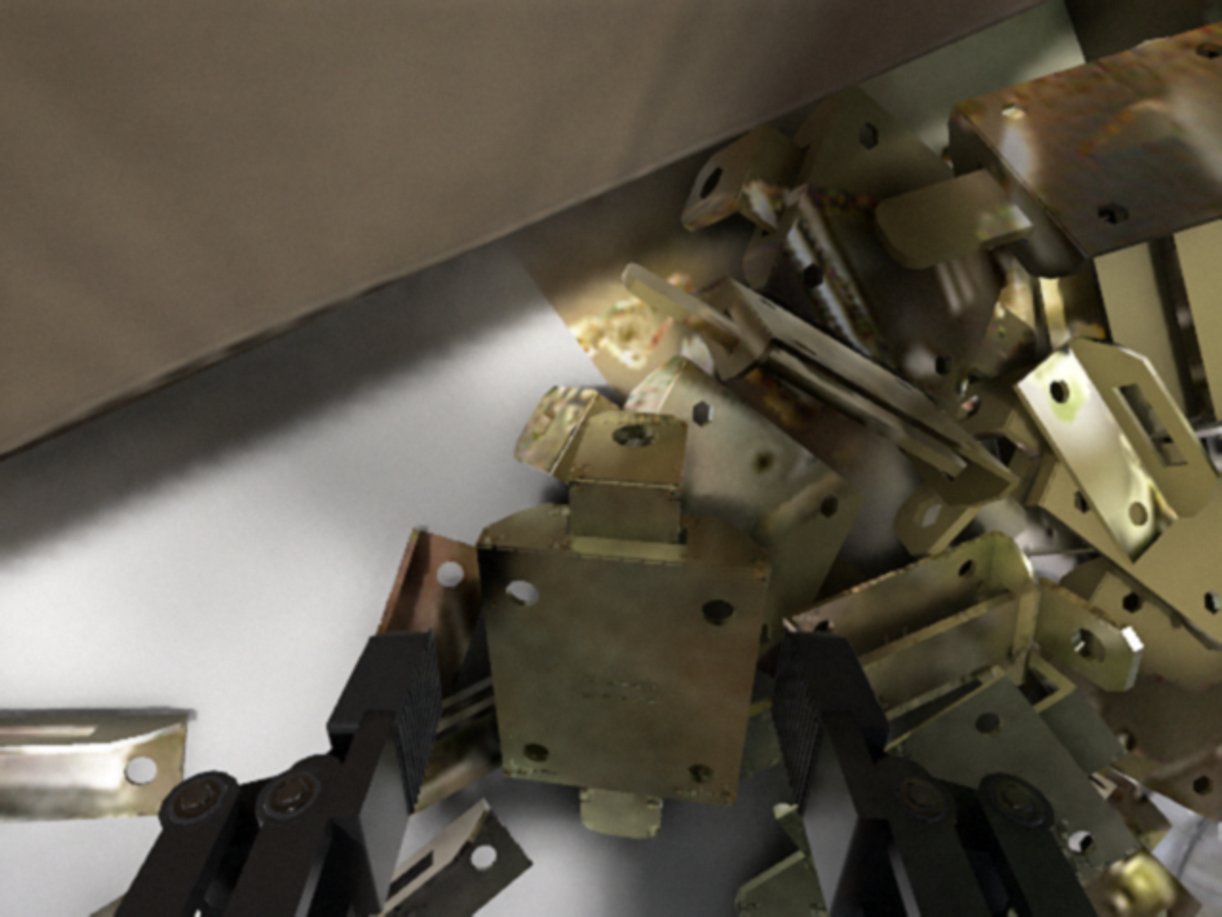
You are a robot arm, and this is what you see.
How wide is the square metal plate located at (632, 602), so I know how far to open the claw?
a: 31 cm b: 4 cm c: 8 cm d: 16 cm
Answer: b
